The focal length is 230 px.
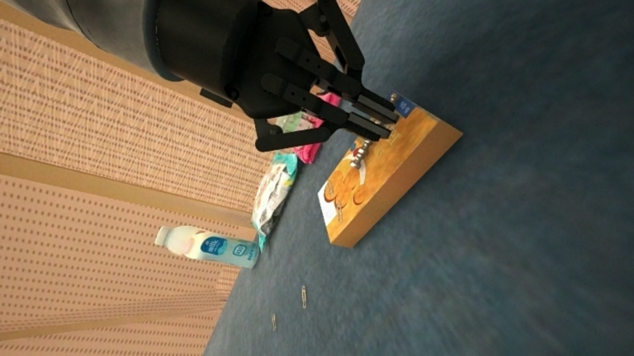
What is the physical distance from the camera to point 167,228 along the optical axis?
1.741 ft

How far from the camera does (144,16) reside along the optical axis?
134mm

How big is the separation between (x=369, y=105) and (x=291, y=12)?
0.286ft

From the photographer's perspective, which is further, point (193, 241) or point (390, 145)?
point (193, 241)

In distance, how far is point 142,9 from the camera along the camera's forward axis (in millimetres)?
132

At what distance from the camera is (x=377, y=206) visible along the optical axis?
8.56 inches

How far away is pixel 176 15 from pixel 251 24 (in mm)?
44

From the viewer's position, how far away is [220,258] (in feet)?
1.812

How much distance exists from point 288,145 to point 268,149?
16 mm

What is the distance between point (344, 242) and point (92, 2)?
260 mm

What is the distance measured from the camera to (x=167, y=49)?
0.149 meters

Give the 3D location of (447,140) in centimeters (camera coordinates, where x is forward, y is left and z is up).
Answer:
(18.1, -10.3, 3.0)

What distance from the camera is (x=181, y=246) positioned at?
0.516m

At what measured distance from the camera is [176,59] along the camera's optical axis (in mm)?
153

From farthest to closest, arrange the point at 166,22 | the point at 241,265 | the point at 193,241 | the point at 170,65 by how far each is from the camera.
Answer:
the point at 241,265
the point at 193,241
the point at 170,65
the point at 166,22

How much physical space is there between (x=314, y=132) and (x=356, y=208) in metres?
0.089

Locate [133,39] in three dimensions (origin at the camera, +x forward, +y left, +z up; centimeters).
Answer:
(14.3, 11.4, 8.6)

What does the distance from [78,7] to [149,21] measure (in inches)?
1.64

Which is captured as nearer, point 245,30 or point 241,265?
point 245,30

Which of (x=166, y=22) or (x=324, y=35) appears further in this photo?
(x=324, y=35)

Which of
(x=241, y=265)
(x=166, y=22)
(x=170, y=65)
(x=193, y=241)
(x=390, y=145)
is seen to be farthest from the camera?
(x=241, y=265)

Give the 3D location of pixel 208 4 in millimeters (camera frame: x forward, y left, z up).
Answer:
(139, 66, 105)

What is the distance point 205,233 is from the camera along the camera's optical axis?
55.2 centimetres
